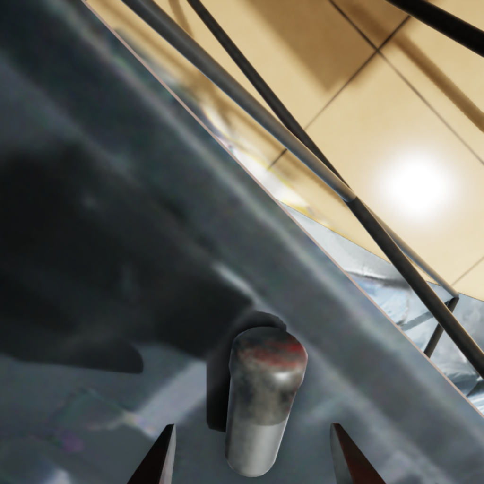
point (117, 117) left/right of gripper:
left
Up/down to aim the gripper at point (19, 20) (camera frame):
up
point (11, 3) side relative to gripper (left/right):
left
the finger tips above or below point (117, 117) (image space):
below
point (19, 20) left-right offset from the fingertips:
left: 5.0 centimetres
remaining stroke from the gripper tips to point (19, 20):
1.8 centimetres
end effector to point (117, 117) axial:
1.8 centimetres
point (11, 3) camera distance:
10.1 centimetres
